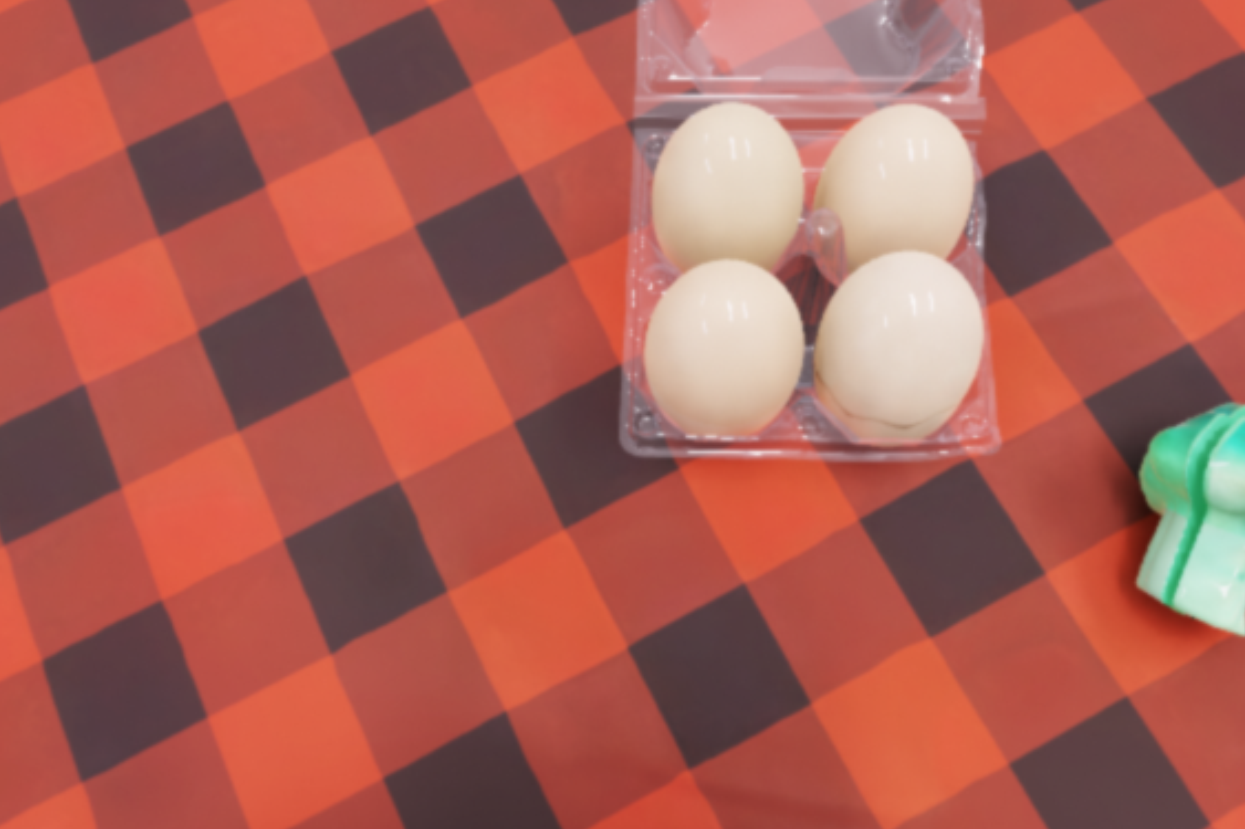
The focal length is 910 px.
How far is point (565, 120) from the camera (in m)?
0.320
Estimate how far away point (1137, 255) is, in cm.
29.8
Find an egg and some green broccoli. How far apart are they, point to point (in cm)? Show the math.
Egg: at (708, 345), depth ≈ 23.0 cm
Green broccoli: at (1243, 494), depth ≈ 23.2 cm
Difference in the image plane ≈ 14.1 cm
Depth difference = 23.2 − 23.0 = 0.2 cm
Straight-line distance = √(difference in the image plane² + depth difference²) = √(14.1² + 0.2²) = 14.1 cm
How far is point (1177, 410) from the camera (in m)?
0.284
